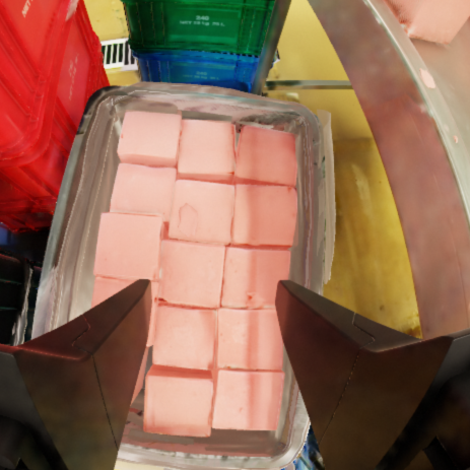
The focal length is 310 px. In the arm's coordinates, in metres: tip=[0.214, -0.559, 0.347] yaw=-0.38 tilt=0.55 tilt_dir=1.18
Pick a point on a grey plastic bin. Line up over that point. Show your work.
Grey plastic bin: at (204, 107)
Going straight down, the gripper lands at: (196, 297)
Error right in the image ≈ 0.007 m
Error up in the image ≈ 0.271 m
Image right, in the arm's axes = (cos(yaw), sin(yaw)) = (cos(-0.38), sin(-0.38)) = (0.929, -0.371)
Image up, in the arm's axes = (-sin(yaw), cos(yaw)) = (0.371, 0.929)
Move = error right × image right + error up × image up = 0.007 × (0.929, -0.371) + 0.271 × (0.371, 0.929) = (0.107, 0.249) m
Target = tip + move = (0.214, -0.559) + (0.107, 0.249) = (0.321, -0.310) m
Length of the move = √(0.107² + 0.249²) = 0.271 m
Lined up to begin with (within 0.02 m)? 0.271 ≥ 0.02, so no
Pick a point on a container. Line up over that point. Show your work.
Container: at (321, 190)
Going straight down, the gripper lands at: (196, 297)
Error right in the image ≈ 0.164 m
Error up in the image ≈ 0.137 m
Image right, in the arm's axes = (cos(yaw), sin(yaw)) = (cos(-0.38), sin(-0.38)) = (0.929, -0.371)
Image up, in the arm's axes = (-sin(yaw), cos(yaw)) = (0.371, 0.929)
Move = error right × image right + error up × image up = 0.164 × (0.929, -0.371) + 0.137 × (0.371, 0.929) = (0.203, 0.066) m
Target = tip + move = (0.214, -0.559) + (0.203, 0.066) = (0.417, -0.493) m
Length of the move = √(0.203² + 0.066²) = 0.213 m
Lined up to begin with (within 0.02 m)? 0.213 ≥ 0.02, so no
